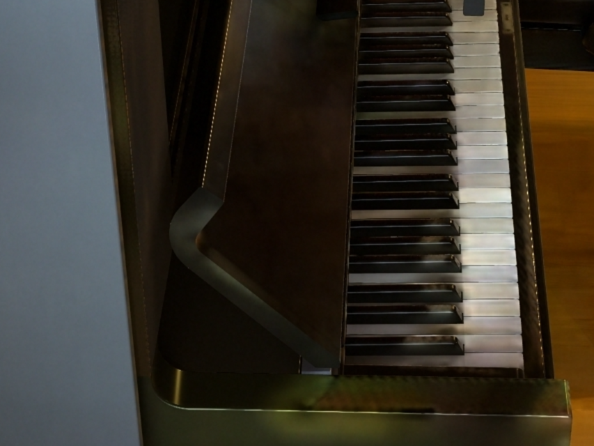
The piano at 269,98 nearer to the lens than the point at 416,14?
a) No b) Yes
b)

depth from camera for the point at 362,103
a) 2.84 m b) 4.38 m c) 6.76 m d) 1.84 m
d)

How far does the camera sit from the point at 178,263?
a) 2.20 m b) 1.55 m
b)

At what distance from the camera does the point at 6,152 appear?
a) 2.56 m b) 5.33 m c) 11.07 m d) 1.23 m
d)

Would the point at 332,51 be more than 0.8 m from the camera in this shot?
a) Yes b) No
a)

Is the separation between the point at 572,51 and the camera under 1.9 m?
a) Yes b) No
b)

